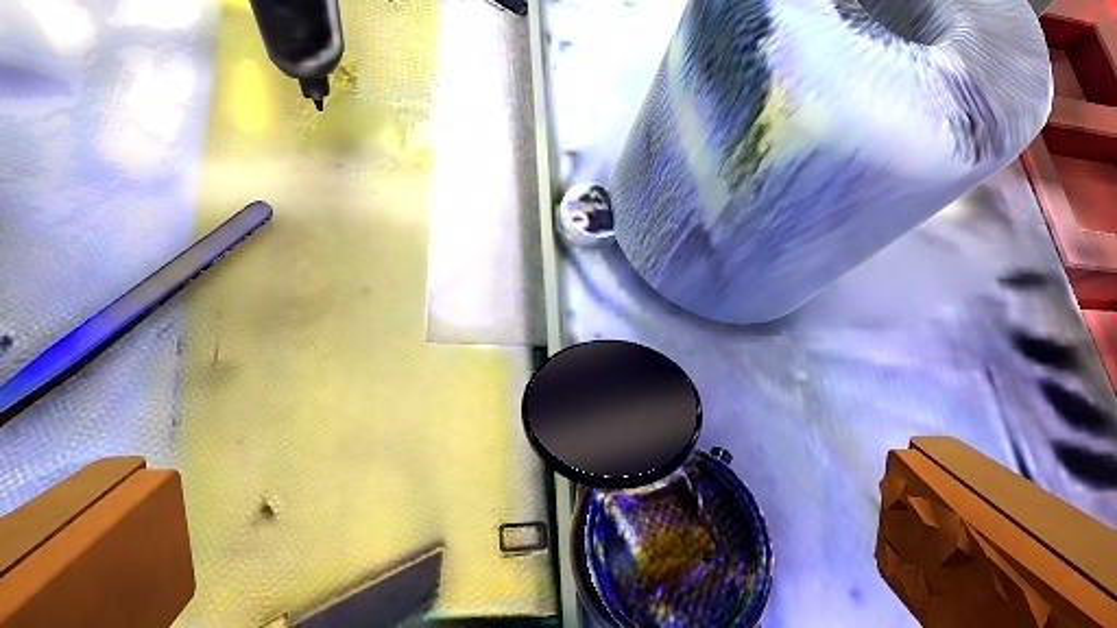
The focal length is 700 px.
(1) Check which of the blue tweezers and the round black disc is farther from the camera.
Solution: I'd go with the blue tweezers.
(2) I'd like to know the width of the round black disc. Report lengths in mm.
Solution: Looks like 43 mm.
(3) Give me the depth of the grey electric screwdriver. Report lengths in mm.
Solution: It's about 227 mm away.
